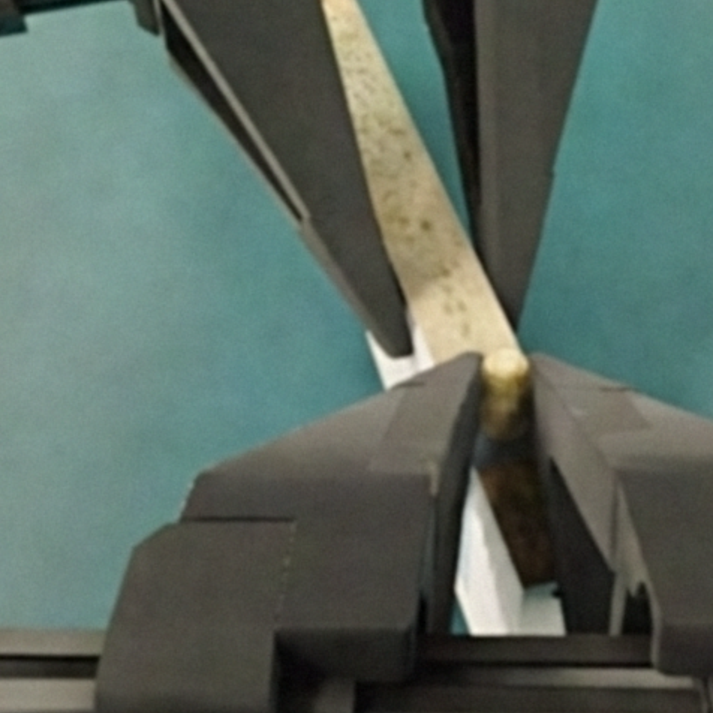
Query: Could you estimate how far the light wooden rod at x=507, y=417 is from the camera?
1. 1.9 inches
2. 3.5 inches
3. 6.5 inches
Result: 3.
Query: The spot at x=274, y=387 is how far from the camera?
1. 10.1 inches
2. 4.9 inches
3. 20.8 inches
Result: 1.
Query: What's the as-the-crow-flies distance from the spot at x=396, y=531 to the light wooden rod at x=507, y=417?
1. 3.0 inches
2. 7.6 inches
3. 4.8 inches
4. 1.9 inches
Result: 1.
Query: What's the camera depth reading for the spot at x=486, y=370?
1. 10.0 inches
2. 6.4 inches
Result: 2.
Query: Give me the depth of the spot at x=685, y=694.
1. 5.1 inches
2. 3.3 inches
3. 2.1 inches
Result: 2.
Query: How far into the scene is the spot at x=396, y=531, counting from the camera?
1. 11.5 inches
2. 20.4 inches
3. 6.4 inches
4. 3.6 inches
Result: 4.
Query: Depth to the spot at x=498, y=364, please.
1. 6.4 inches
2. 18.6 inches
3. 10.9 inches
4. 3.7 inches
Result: 1.
